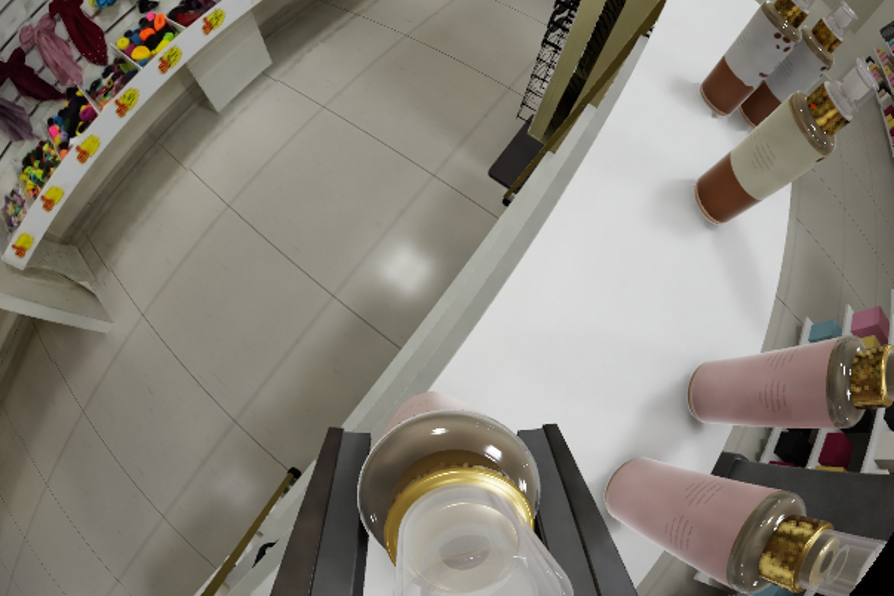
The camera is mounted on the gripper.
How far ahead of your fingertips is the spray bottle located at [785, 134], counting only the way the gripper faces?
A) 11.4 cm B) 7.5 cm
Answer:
B
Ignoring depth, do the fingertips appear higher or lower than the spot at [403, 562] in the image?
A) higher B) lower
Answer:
A
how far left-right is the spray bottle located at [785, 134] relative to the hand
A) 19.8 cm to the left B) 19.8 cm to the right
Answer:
B
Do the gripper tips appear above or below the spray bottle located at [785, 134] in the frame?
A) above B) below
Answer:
B
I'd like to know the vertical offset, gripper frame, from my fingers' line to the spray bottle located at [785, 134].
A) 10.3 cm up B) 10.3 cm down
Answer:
A
